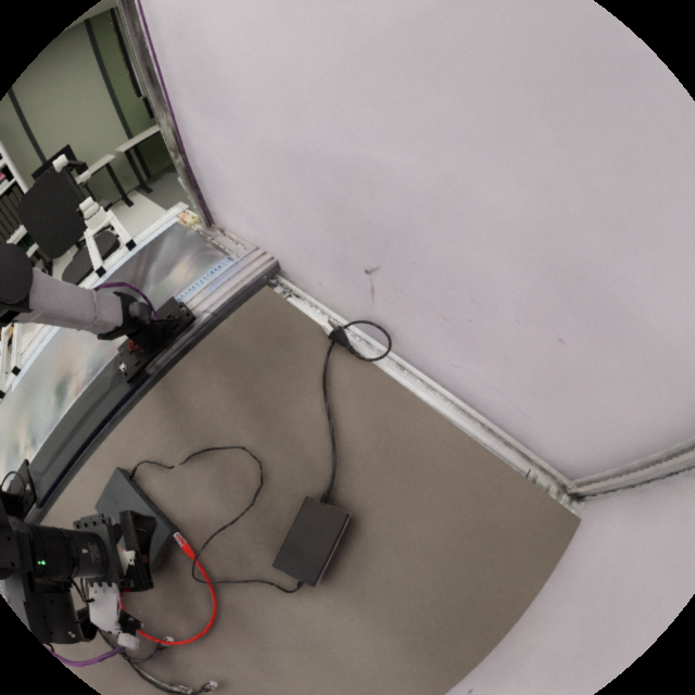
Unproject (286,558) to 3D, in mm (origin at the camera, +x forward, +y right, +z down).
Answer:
(286, -74, 256)

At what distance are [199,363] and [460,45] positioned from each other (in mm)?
561

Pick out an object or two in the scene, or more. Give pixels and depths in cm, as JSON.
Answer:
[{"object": "black power adapter", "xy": [318, 529], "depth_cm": 30.5}]

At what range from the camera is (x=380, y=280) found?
40.2 cm

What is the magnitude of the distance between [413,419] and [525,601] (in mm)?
334

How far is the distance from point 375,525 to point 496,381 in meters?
0.252

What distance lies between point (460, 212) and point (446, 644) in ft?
1.698

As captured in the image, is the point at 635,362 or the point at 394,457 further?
the point at 394,457

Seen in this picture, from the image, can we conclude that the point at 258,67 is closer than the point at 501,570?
Yes

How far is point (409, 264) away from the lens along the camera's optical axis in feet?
1.099

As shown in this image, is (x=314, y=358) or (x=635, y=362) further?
(x=314, y=358)

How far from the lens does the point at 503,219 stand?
20.7 centimetres

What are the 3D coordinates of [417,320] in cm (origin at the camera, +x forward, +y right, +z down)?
(40.6, 9.9, -3.8)

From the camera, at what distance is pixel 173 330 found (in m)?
0.511

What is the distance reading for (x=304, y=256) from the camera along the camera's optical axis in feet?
1.673

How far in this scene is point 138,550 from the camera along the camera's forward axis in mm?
219

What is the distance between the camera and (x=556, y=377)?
0.896 ft

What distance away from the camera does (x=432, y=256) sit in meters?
0.300
